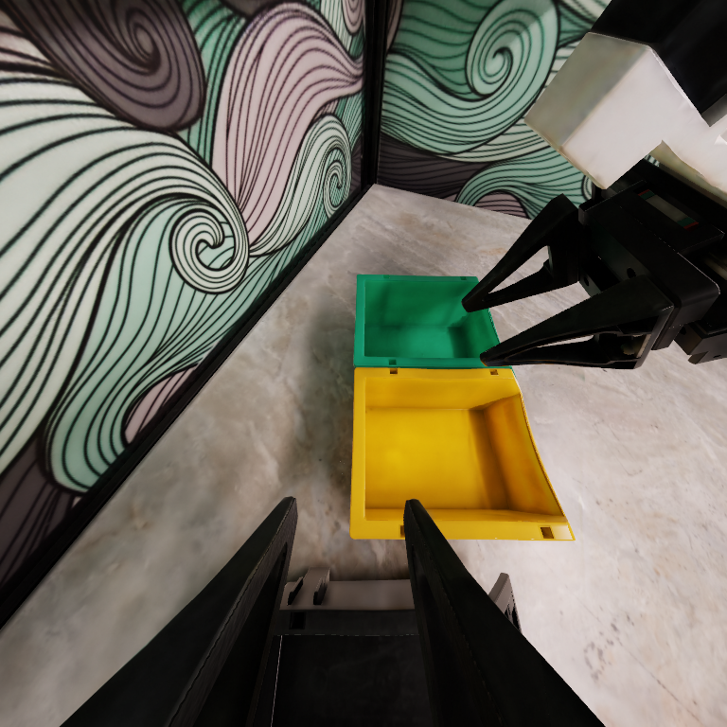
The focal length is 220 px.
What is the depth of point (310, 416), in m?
0.250
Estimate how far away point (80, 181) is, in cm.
16.3
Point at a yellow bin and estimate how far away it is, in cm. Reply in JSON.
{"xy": [419, 416], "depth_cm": 25.2}
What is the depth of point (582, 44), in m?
0.066
